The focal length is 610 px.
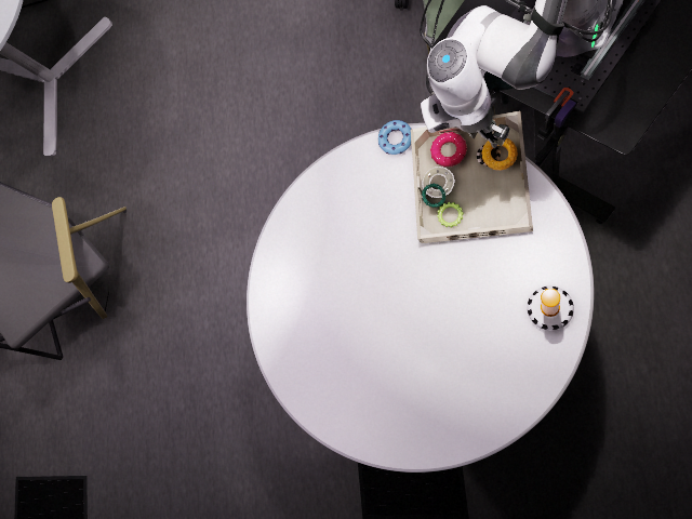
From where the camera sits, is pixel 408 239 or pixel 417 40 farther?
pixel 417 40

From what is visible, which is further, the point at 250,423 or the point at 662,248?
the point at 250,423

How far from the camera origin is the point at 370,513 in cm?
254.0

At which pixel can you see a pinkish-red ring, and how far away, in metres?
[435,148], 1.605 metres

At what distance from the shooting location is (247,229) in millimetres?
2974

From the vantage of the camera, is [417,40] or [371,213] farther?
[417,40]

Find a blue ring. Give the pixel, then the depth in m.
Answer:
(401,145), 1.639 m

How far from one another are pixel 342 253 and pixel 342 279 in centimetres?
7.1

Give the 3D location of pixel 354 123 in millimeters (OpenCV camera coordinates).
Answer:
(39, -645, 2912)

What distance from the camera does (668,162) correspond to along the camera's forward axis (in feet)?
8.075

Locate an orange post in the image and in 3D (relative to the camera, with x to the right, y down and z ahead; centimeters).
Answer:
(548, 311), at (45.7, 11.8, 138.1)

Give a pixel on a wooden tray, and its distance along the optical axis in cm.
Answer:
(508, 195), 154.9 cm

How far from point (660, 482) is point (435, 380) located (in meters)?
1.301

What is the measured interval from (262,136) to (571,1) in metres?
1.944

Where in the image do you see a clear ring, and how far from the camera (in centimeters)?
(438, 171), 159.7 centimeters

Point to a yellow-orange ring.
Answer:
(497, 164)

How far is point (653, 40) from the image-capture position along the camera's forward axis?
152.0cm

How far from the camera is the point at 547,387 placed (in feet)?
4.709

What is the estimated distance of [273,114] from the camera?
10.028 feet

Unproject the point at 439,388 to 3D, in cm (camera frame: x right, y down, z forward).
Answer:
(23.1, 31.9, 151.1)

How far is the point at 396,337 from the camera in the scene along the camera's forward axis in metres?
1.570

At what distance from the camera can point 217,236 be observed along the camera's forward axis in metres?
3.015

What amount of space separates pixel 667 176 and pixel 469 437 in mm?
1590
